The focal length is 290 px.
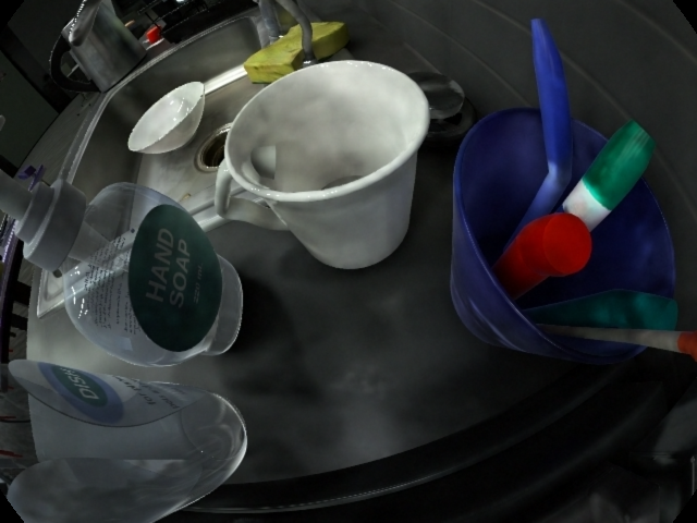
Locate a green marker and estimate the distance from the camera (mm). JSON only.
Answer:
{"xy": [596, 191], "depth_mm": 64}

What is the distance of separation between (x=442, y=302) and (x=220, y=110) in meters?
0.55

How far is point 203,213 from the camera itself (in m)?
0.20

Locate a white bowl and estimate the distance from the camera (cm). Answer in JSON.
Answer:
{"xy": [156, 124], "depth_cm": 44.1}

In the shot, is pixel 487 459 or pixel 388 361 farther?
pixel 388 361

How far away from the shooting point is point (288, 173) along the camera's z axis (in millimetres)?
155

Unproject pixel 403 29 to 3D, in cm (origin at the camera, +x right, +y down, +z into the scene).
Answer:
(6.3, -26.4, 24.9)

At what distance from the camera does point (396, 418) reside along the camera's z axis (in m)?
0.14

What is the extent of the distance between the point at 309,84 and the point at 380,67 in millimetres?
37

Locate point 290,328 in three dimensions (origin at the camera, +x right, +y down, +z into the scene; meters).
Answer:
(-0.034, 0.039, 0.163)

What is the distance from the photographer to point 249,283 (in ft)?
0.58

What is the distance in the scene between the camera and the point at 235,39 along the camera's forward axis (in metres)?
0.44

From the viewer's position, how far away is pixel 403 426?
0.13 m

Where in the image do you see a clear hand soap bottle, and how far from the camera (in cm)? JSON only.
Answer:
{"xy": [147, 263], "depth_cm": 9.1}

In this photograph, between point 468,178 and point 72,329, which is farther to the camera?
point 72,329

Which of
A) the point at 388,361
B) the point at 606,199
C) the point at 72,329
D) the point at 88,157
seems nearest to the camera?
the point at 606,199

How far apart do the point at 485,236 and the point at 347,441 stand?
0.14 metres

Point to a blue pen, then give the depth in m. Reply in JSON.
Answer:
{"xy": [550, 88], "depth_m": 0.068}

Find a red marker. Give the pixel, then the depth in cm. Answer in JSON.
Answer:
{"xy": [552, 241], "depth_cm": 5.7}

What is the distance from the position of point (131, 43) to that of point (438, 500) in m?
0.86

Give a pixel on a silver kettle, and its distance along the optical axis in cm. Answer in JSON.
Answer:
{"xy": [102, 62], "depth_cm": 36.0}

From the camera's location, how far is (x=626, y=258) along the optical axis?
83mm

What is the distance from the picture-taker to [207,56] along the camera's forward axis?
44.9cm
